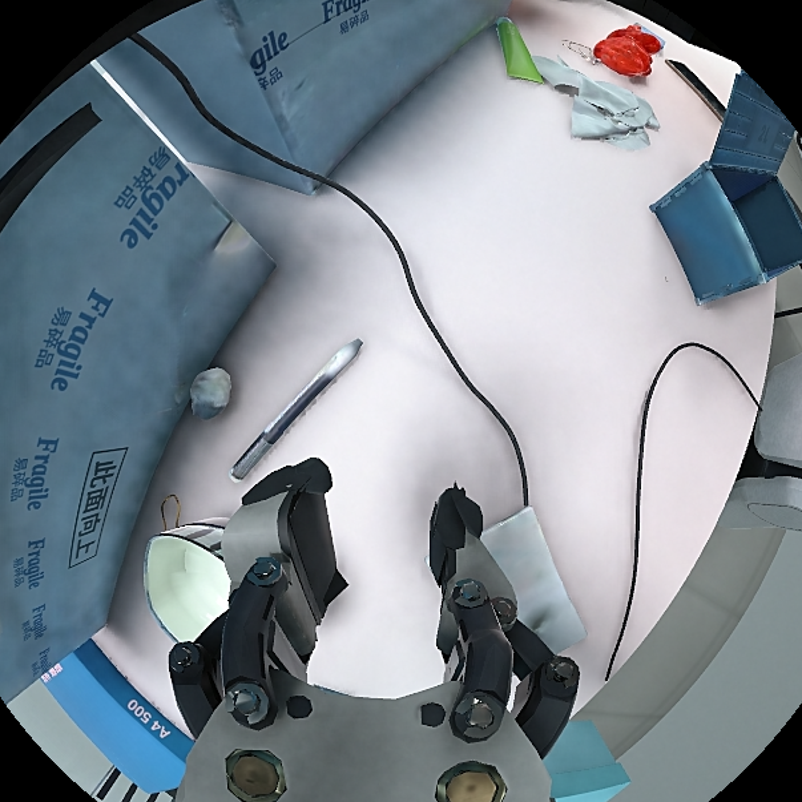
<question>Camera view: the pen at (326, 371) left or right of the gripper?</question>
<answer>left</answer>
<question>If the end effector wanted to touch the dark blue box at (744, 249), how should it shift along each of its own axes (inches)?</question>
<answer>right: 11.1 inches, then up: 5.5 inches, then forward: 3.9 inches</answer>
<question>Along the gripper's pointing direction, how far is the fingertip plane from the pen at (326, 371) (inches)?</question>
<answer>approx. 4.6 inches</answer>
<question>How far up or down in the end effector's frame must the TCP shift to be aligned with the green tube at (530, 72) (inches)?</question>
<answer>up: 12.7 inches</answer>
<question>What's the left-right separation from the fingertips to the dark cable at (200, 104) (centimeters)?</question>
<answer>left: 8.6 centimeters</answer>
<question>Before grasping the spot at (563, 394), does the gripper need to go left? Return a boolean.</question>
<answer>false</answer>
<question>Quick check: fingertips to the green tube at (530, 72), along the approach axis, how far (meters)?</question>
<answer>approx. 0.277 meters</answer>
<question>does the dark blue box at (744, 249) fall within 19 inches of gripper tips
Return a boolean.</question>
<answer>true</answer>
